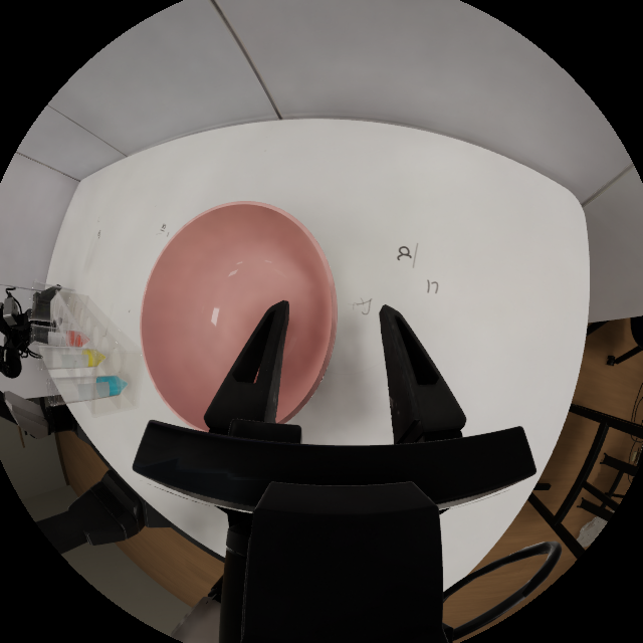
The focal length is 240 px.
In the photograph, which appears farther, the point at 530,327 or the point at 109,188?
the point at 109,188

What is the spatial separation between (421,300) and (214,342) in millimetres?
177

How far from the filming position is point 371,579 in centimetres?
1.9

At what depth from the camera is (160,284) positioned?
0.157 m

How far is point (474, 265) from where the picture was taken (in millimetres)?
167

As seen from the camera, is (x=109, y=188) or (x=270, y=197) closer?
(x=270, y=197)

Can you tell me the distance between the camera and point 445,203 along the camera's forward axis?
176mm

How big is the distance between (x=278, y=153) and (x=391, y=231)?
6.11 inches

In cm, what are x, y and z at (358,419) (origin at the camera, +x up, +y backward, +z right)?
(-7.8, -18.0, 2.9)

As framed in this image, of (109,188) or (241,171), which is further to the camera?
(109,188)

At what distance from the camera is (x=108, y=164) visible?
13.35 inches

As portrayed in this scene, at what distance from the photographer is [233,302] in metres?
0.203

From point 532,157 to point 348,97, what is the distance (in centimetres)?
20.9

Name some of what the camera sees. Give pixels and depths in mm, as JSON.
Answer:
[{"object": "clear test tube rack", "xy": [79, 328], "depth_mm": 183}]

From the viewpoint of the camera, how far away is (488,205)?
0.166m

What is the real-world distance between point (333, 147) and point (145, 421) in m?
0.392

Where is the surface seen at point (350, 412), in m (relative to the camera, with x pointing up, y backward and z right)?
(-0.072, -0.182, 0.023)

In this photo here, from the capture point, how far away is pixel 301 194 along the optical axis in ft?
0.675
